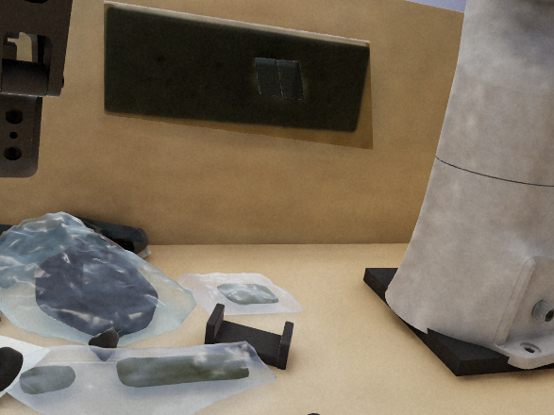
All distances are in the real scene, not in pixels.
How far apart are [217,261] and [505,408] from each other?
1.003 ft

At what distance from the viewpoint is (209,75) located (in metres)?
0.54

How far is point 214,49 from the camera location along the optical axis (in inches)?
21.09

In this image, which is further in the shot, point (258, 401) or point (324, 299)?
point (324, 299)

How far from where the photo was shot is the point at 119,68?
20.13 inches

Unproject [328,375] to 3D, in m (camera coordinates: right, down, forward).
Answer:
(0.038, 0.124, 0.393)

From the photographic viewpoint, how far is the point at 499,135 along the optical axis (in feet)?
1.34

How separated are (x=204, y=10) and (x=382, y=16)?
0.640ft

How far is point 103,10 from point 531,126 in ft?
1.24

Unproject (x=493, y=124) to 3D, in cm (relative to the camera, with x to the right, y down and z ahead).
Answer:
(16.5, -6.4, 40.9)

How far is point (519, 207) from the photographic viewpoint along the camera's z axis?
416mm

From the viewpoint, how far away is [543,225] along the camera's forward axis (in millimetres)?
426

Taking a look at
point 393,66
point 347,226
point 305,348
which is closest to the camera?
point 305,348

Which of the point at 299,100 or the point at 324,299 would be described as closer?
the point at 324,299

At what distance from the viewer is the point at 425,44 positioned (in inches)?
24.32

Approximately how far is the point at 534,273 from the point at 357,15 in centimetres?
32.3

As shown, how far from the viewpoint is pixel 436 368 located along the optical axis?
1.385ft
